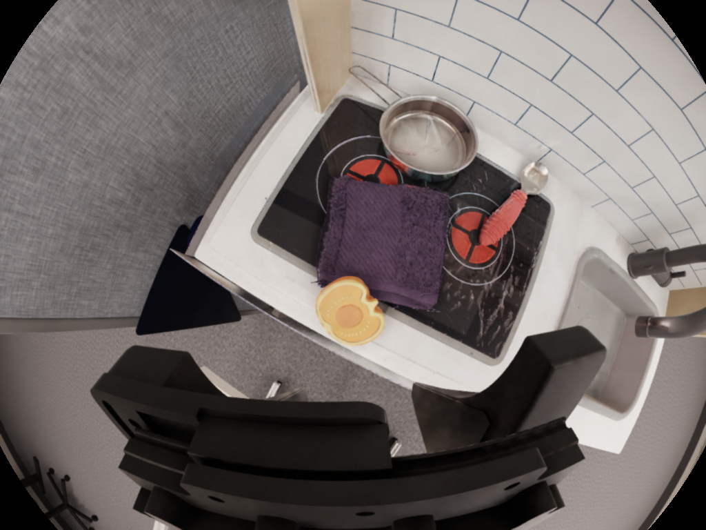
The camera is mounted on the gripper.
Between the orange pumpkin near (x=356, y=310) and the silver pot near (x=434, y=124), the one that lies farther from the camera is the silver pot.
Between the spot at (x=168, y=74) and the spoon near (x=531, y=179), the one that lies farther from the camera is the spoon near (x=531, y=179).
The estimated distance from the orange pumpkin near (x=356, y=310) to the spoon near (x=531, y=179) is 23.9 centimetres.
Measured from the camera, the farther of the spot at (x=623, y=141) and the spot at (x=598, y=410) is the spot at (x=598, y=410).
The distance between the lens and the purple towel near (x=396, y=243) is 23.4 centimetres.
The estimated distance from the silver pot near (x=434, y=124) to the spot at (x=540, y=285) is 20.6 centimetres.
